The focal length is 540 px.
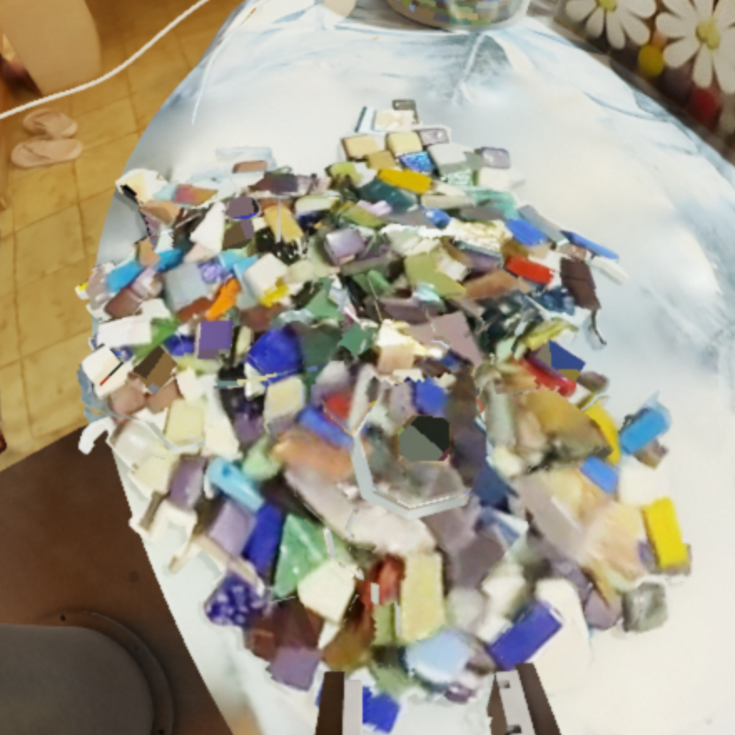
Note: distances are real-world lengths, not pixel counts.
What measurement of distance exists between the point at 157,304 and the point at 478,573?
129mm

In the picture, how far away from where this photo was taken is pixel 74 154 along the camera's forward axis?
127.3cm

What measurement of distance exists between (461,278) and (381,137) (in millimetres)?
80

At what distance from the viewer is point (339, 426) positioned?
146 millimetres

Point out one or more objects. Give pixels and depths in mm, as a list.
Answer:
- mosaic wooden box [727,25]: 181 mm

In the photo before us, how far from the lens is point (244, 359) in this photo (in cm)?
15.9

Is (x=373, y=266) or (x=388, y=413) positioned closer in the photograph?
(x=388, y=413)

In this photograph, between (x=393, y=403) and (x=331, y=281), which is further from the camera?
(x=331, y=281)

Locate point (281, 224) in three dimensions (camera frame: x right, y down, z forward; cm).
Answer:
(-3.1, -5.1, 18.7)

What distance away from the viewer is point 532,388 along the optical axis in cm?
15.9

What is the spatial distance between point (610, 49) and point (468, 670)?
1.002 ft

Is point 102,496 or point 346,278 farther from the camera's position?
point 102,496

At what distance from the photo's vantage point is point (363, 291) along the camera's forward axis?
16.9 centimetres

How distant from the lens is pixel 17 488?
0.54 m

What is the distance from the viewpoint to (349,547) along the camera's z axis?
13.6 centimetres

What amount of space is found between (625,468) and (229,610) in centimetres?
12.0

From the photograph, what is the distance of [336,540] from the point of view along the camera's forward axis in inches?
5.35

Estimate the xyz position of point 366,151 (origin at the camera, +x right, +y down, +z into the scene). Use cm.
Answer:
(0.0, -8.7, 20.6)
